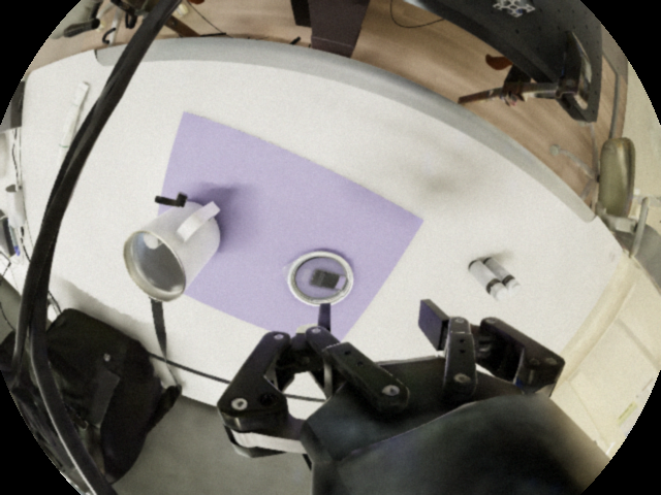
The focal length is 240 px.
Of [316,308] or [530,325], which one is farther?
[530,325]

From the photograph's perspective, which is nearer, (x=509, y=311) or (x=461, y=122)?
(x=461, y=122)

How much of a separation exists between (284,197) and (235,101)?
0.421 ft

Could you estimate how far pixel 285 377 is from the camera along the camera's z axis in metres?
0.109

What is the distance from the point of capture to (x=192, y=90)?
0.694 ft

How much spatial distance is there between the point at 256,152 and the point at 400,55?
0.906 m

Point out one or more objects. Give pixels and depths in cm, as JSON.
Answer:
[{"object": "bottle", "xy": [488, 284], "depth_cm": 27.2}, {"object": "white mug", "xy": [154, 266], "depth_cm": 24.2}, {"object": "chair", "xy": [598, 209], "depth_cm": 63.3}]

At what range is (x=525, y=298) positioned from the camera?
14.43 inches

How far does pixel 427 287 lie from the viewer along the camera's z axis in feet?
1.113

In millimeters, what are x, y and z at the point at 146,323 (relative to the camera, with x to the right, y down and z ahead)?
(-367, 151, 370)

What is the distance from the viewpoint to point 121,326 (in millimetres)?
379

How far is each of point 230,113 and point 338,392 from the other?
0.917ft

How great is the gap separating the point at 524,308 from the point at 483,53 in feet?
3.627

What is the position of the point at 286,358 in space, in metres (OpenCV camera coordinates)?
(-0.021, 0.053, 0.107)

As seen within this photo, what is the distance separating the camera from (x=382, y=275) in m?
0.324

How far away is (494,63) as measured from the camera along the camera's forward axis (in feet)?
0.737

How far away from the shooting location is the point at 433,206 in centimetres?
28.5

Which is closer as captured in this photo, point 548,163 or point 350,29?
point 350,29
